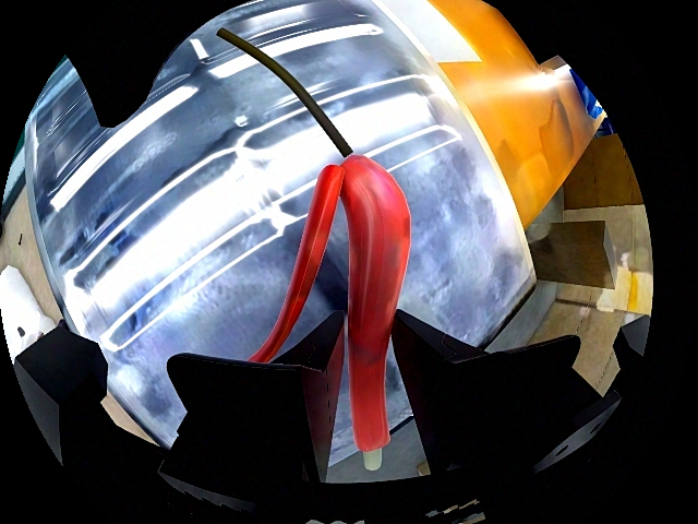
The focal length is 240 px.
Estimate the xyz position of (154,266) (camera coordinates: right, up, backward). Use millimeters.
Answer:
(-108, -3, -105)

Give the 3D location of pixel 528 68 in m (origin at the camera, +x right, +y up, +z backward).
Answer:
(0.357, 0.385, -0.275)

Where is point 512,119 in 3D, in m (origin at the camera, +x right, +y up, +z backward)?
(0.232, 0.203, -0.249)

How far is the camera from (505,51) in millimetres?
254

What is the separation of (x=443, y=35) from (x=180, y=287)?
40.7 cm

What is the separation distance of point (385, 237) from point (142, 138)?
0.506 feet

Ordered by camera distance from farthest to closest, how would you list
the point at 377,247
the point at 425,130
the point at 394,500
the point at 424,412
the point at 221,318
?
the point at 425,130 → the point at 221,318 → the point at 377,247 → the point at 424,412 → the point at 394,500

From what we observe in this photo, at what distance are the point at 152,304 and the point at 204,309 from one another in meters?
0.04

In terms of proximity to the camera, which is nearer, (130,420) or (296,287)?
(296,287)

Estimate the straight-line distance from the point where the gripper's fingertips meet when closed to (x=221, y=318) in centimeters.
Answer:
7.6

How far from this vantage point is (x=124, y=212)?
9.4 centimetres

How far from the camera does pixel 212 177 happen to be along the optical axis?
11.1 centimetres

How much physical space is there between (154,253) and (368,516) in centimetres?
14.5

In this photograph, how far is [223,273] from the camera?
0.371 ft

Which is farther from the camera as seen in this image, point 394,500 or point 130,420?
point 130,420

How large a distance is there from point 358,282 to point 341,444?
0.12 m

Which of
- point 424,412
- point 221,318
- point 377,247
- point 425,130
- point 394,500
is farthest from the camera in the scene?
point 425,130

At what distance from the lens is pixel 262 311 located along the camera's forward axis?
0.12m

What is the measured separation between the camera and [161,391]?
10.5cm

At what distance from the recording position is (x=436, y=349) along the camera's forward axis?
64 mm

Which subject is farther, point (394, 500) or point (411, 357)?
point (411, 357)

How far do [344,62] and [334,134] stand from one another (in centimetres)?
8.7

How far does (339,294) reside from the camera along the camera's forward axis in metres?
0.13

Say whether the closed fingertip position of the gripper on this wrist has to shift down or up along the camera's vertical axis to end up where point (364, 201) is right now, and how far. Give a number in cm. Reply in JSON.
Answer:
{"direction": "up", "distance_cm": 5.1}

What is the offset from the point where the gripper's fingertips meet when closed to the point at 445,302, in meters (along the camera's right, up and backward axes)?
(0.058, 0.000, -0.043)

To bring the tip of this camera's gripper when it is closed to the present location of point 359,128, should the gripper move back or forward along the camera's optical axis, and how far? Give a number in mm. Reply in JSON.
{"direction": "forward", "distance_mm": 20}

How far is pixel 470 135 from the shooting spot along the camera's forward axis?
151 millimetres
